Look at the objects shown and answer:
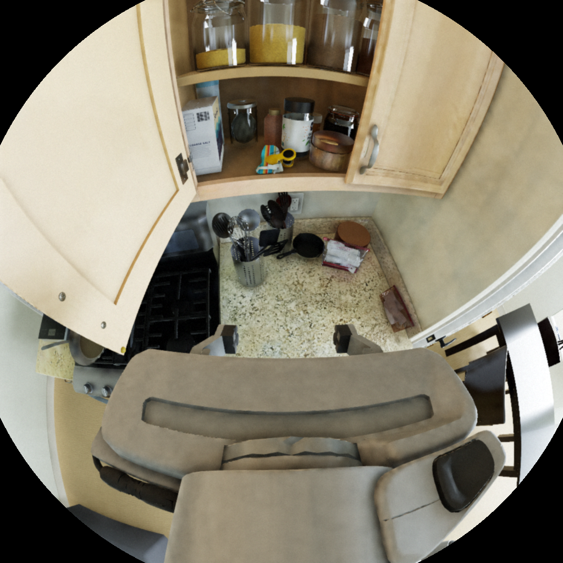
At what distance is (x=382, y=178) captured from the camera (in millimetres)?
438

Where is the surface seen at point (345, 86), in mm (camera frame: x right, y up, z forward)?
(198, 604, 450)

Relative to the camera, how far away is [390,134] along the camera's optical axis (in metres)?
0.34

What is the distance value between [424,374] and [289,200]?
2.762ft

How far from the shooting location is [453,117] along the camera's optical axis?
280 mm

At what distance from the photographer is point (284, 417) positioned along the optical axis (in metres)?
0.08

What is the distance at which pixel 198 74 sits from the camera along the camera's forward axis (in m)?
0.23

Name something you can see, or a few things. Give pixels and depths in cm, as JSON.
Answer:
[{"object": "cabinet door", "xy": [429, 126], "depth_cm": 31.4}, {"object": "clear plastic bag", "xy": [349, 253], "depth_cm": 87.7}, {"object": "stove grate", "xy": [150, 319], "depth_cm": 73.3}, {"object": "small packet", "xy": [277, 160], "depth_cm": 44.1}]

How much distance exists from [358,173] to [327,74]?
23.1 cm

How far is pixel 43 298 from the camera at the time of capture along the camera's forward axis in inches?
4.34

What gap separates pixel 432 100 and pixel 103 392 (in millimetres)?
1337

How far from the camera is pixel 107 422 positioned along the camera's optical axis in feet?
0.20

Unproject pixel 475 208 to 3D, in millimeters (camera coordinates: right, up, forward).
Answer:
(543, 204, 406)

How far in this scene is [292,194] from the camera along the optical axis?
83.7 centimetres

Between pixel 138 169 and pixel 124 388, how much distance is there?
28.6cm

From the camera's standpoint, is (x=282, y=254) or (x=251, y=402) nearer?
(x=251, y=402)

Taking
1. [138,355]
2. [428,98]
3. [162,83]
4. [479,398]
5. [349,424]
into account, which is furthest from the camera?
[479,398]

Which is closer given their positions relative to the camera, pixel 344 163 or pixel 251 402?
pixel 251 402
